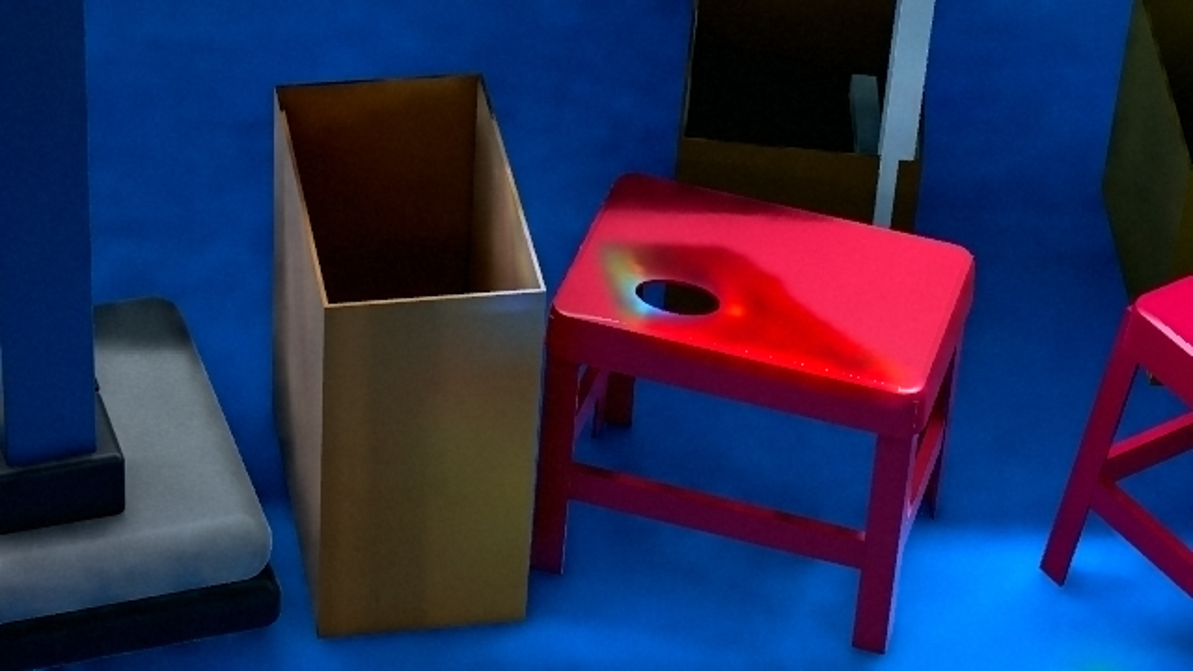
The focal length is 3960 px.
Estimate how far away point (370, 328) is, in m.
4.324
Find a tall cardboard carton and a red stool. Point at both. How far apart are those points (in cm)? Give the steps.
Tall cardboard carton: at (453, 267), depth ≈ 482.5 cm
Red stool: at (856, 356), depth ≈ 443.9 cm
Difference in the image plane ≈ 47.7 cm
Depth difference = 482.5 - 443.9 = 38.6 cm
Distance = √(difference in the image plane² + depth difference²) = √(47.7² + 38.6²) = 61.4 cm
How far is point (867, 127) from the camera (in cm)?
516.2
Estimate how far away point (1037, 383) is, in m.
5.047
